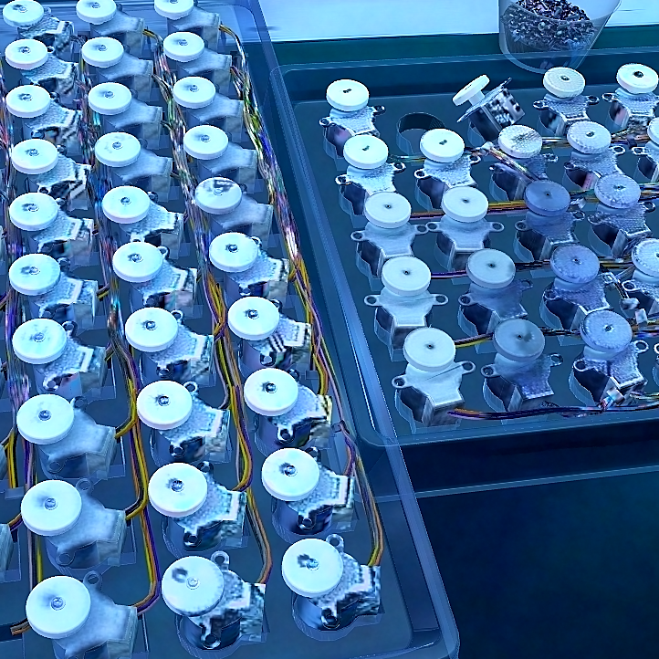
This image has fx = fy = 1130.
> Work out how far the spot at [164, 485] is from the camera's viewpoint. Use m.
roughly 0.419 m
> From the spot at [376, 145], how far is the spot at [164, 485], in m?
roughly 0.220 m
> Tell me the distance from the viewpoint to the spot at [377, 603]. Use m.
roughly 0.407 m
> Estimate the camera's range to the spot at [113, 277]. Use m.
roughly 0.501 m
